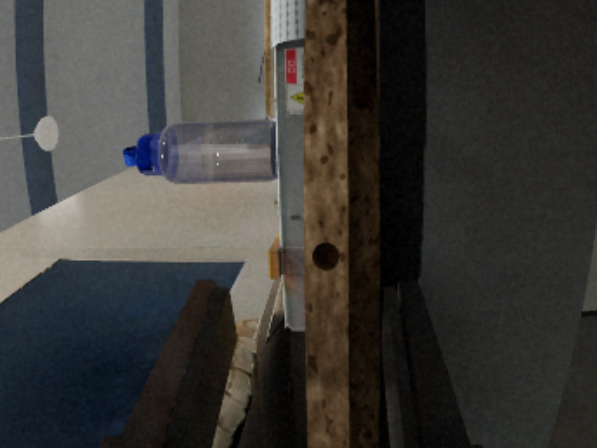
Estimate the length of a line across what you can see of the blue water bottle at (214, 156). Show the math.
Real span ≈ 9.7 cm
Edge pixels: (214, 121), (214, 184)
Span in the image = 184 - 121 = 63 px
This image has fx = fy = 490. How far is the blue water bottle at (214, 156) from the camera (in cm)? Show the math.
Distance from the camera = focal length * real span / span in the image = 490 * 9.7 / 63 = 75.4 cm
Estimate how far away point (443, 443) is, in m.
0.06
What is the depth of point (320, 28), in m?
0.09
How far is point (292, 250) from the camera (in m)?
0.76
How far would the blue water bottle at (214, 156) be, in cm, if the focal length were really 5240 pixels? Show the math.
Distance from the camera = focal length * real span / span in the image = 5240 * 9.7 / 63 = 806.8 cm
